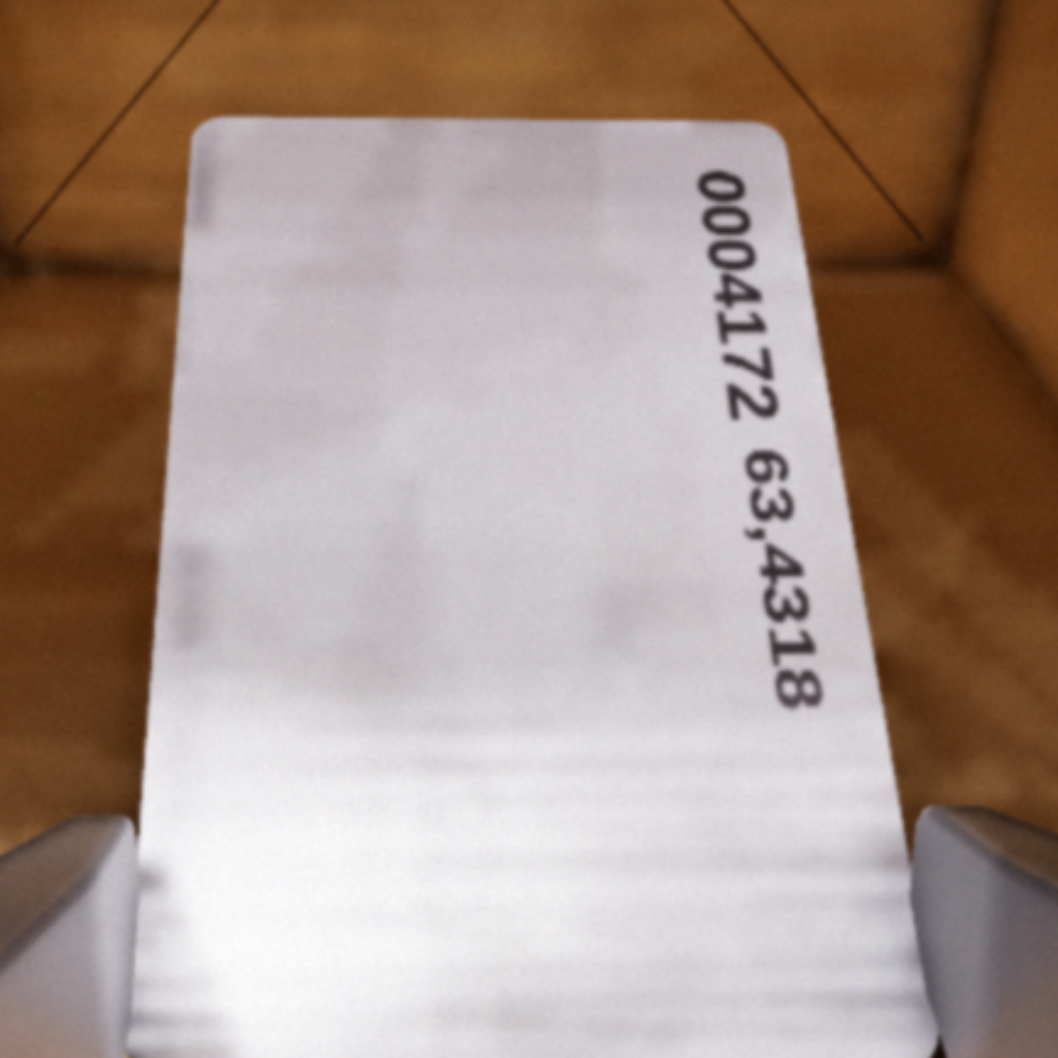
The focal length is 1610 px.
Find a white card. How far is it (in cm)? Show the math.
Location: (481, 833)
Endpoints: (157, 601), (863, 601)
Size in the image = 863 - 157 = 706 px
True size ≈ 5.4 cm
Depth = focal length · true size / size in the image = 1610 · 5.4 / 706 = 12.3 cm
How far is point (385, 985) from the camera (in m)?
0.107
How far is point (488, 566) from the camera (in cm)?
12.4
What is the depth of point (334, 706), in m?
0.117
